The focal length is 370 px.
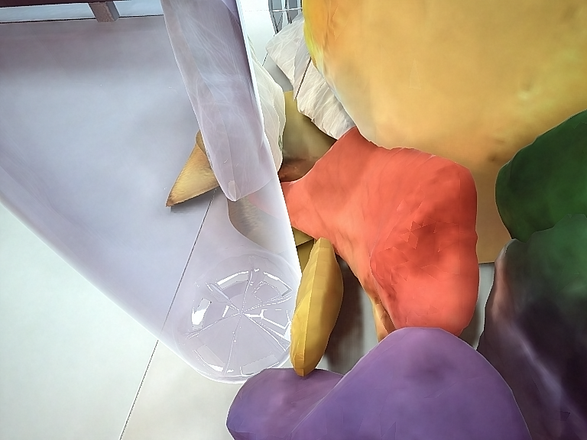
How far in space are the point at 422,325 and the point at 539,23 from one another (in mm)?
73

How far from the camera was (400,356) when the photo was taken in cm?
8.5

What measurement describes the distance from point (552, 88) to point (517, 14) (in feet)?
0.058

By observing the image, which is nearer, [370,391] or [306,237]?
[370,391]

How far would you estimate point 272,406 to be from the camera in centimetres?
11.3

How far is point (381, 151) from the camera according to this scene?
0.414 ft

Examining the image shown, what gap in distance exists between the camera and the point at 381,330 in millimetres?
119

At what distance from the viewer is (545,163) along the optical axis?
0.258 ft

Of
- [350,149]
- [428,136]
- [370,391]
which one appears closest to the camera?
[370,391]

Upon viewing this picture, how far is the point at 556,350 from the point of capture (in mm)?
79

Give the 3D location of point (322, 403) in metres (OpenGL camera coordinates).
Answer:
(0.007, -0.046, -0.093)

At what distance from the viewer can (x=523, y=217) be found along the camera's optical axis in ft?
0.278

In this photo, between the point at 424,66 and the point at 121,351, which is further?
the point at 121,351

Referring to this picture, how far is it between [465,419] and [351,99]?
0.326 feet

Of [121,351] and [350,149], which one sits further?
[121,351]

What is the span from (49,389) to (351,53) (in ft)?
0.639

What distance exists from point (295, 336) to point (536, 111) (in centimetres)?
9.0

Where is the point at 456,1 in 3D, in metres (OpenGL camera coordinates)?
(0.037, 0.049, -0.084)

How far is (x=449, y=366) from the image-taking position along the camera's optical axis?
0.260ft

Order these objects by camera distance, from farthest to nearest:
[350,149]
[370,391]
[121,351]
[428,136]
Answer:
1. [121,351]
2. [350,149]
3. [428,136]
4. [370,391]

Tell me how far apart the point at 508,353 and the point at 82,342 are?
186 millimetres

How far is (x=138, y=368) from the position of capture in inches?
6.87

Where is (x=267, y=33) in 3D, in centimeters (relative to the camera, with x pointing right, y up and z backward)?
(-2.5, 17.4, -34.9)
